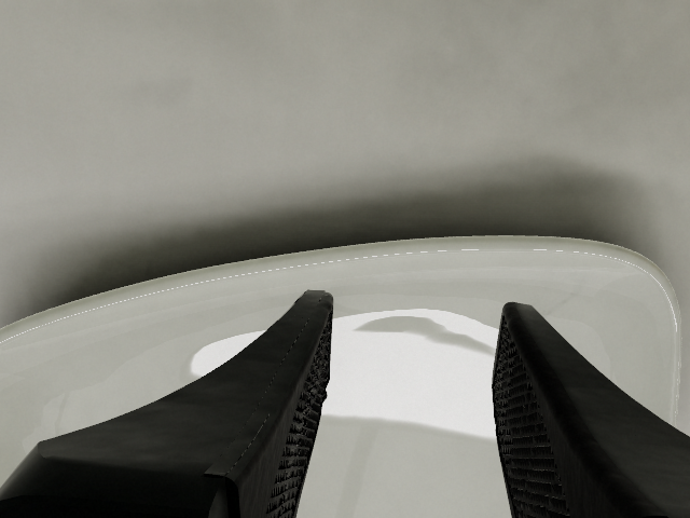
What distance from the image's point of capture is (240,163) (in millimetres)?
180

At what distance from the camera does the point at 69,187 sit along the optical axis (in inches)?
7.11

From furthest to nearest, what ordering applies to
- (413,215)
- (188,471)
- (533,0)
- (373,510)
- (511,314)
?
(373,510)
(413,215)
(533,0)
(511,314)
(188,471)

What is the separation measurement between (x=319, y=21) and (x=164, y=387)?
0.126m

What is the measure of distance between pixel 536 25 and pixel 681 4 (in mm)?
43

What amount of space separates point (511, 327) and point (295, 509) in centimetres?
4.9

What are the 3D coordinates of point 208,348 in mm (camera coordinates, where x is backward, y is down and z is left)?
(-193, 29, 44)

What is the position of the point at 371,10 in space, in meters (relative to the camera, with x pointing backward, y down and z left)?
(-0.165, -0.070, -0.008)

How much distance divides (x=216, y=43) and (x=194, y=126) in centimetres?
2.5

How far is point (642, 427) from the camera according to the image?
0.074 meters

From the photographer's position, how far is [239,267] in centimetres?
17.0

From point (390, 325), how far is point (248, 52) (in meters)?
0.095

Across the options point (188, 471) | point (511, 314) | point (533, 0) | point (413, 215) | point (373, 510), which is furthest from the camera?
point (373, 510)

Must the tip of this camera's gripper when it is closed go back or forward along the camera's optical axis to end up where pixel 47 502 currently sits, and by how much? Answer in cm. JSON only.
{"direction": "back", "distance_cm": 7.2}

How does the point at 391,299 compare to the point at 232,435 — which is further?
the point at 391,299

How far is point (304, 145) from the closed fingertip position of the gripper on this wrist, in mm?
79

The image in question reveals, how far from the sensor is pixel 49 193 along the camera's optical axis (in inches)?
7.13

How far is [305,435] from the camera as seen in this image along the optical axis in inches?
4.10

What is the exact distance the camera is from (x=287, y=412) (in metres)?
0.079

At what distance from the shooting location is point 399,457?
214 mm

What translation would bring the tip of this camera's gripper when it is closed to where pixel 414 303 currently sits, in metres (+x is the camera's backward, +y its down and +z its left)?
(-0.066, -0.001, -0.008)

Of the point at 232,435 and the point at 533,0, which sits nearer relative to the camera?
the point at 232,435

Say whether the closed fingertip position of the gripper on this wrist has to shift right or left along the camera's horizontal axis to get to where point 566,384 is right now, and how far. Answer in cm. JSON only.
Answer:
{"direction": "right", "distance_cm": 1.8}

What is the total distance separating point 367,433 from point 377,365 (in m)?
0.029

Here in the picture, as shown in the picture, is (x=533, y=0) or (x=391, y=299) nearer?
(x=533, y=0)

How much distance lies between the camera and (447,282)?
184mm

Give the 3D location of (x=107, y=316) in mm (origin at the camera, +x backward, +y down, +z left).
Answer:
(-174, 17, 70)
